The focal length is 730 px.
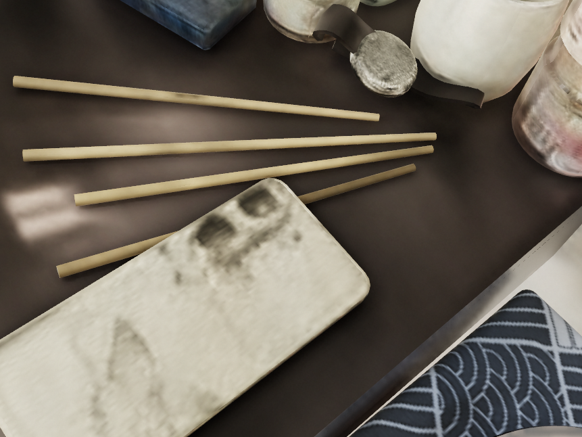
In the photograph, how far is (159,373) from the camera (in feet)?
0.99

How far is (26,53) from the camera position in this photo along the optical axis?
0.40m

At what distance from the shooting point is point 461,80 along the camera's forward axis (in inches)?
15.80

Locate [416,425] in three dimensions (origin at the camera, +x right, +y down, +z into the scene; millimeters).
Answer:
(66, 108, 387)

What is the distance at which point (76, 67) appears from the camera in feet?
1.31

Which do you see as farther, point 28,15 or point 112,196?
point 28,15

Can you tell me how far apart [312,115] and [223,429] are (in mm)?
181

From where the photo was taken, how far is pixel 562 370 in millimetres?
421

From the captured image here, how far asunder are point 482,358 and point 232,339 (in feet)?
0.56

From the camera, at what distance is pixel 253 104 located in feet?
1.30

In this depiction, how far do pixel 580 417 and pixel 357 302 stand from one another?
16.1 centimetres

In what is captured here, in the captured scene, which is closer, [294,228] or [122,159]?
[294,228]

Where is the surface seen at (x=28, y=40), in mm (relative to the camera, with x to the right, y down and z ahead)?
(-148, -101, 405)

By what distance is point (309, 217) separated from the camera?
1.152 feet

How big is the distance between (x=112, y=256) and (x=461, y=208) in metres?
0.18

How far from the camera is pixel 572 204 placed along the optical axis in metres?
0.40

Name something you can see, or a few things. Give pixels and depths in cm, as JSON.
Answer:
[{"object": "chopstick", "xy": [215, 178], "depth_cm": 36.6}, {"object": "phone", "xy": [113, 393], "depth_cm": 29.3}]

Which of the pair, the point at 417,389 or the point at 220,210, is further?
the point at 417,389
